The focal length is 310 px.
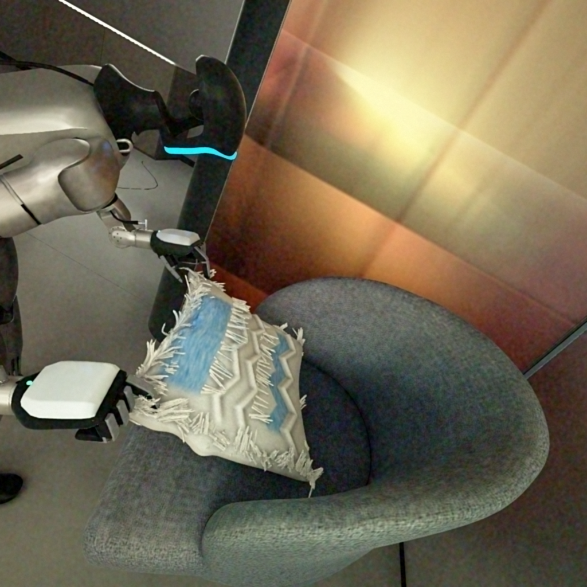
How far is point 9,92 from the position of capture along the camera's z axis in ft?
1.392

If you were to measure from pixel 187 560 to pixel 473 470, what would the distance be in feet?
1.619

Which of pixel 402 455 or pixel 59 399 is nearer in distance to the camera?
pixel 59 399

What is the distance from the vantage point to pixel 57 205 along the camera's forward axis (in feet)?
1.277

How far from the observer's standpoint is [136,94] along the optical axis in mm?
466

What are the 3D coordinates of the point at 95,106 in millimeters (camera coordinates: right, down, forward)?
(-272, -257, 425)

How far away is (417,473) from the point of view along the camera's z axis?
1.799 feet

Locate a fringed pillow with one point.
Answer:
[216, 383]

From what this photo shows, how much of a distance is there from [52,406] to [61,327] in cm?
104.7

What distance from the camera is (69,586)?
70.6 cm

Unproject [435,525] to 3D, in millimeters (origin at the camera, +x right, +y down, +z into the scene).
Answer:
(186, 303, 404)

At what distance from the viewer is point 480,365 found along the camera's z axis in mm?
733

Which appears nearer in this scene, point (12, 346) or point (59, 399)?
point (59, 399)

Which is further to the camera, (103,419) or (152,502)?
(152,502)

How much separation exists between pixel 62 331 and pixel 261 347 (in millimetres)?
945

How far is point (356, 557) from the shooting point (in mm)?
610

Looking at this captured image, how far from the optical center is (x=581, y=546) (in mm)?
641

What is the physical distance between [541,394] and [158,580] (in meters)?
1.158
